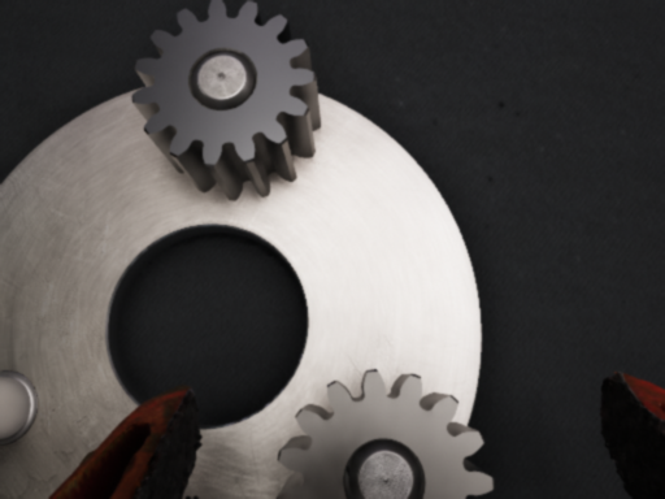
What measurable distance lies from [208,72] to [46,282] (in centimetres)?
6.9

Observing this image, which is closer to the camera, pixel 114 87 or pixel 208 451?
pixel 208 451

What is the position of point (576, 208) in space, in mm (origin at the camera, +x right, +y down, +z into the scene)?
(66, -11, 155)

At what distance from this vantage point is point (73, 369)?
0.464 ft

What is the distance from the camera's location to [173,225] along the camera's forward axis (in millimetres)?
149

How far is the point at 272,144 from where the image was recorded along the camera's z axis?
0.129 metres

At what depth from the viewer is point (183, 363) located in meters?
0.149

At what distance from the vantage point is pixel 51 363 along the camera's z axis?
14.2 cm

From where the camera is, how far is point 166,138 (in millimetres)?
132

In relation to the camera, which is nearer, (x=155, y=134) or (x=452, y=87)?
(x=155, y=134)

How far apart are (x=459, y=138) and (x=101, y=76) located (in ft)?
0.348

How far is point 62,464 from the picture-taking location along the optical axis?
0.448ft

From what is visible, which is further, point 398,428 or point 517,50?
point 517,50

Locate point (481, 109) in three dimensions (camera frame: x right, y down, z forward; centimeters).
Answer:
(4.2, -4.0, 16.2)

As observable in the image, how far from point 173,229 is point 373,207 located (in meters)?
0.052

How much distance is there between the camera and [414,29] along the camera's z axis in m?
0.169

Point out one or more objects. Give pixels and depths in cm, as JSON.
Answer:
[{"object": "gear", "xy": [174, 111], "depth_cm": 12.8}]
